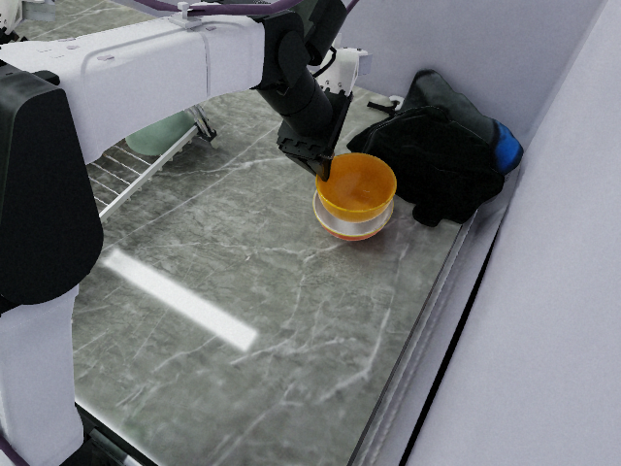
In this image, the depth of the black cloth at (416, 145) is roughly 666 mm.
distance from the black cloth at (416, 145) to the silver dish rack at (207, 134) is roughly 344 mm
From the viewpoint of this photo, pixel (140, 427) is 509 mm away.
Checking pixel (59, 12) against the silver dish rack at (207, 134), the one with less depth is the silver dish rack at (207, 134).
The depth of the yellow bowl at (348, 193) is 617 mm.
The segment joining pixel (59, 12) and the yellow bowl at (348, 193) has a length of 906 mm.
The depth of pixel (70, 23) is 973 mm.
